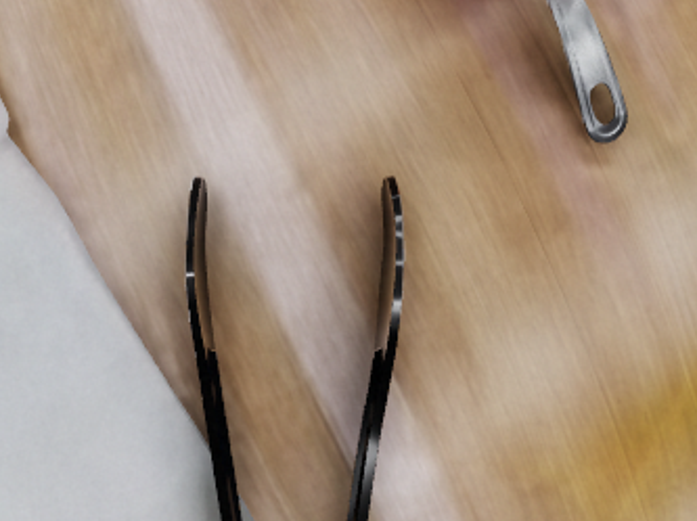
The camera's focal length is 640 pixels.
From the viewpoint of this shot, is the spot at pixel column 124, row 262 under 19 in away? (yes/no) yes
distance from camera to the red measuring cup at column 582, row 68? 8.1 in
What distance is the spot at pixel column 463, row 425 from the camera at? 8.2 in
